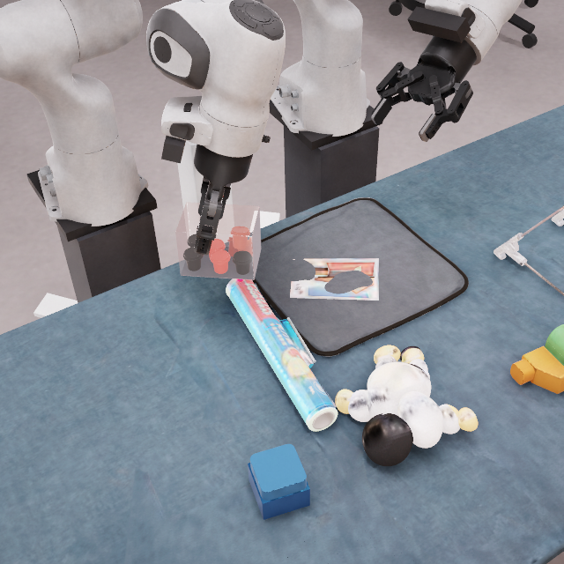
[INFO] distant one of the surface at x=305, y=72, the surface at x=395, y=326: the surface at x=305, y=72
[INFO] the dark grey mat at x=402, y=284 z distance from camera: 1.3 meters
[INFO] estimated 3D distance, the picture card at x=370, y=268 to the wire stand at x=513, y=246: 0.2 meters
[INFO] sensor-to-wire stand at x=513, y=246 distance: 1.4 meters
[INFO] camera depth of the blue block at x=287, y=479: 1.0 meters
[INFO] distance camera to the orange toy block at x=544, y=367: 1.2 meters
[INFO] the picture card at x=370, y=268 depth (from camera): 1.4 meters
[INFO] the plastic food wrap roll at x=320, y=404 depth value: 1.1 meters
